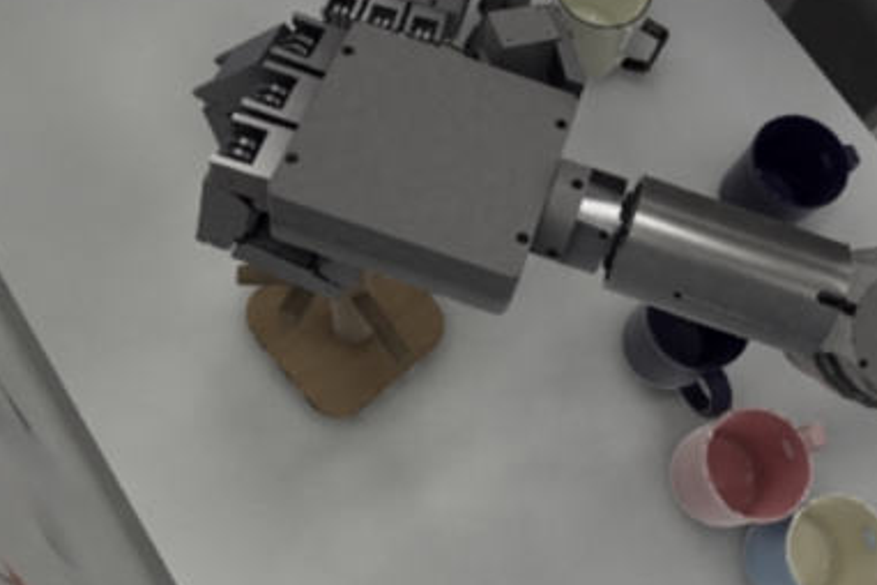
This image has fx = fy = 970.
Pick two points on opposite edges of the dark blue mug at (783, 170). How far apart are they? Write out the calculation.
Actual size ~ 7.8 cm
Opposite edges: (749, 145), (828, 204)
Size in pixels = sqrt((828 - 749)**2 + (204 - 145)**2) = 99 px
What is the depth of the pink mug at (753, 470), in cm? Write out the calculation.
Actual size ~ 10.0 cm
Opposite edges: (677, 451), (809, 484)
Size in pixels = sqrt((809 - 677)**2 + (484 - 451)**2) = 136 px
Depth = focal length * actual size / size in pixels = 970 * 10.0 / 136 = 71.3 cm
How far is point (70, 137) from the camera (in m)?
0.789
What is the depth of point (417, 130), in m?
0.389
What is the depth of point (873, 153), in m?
0.887
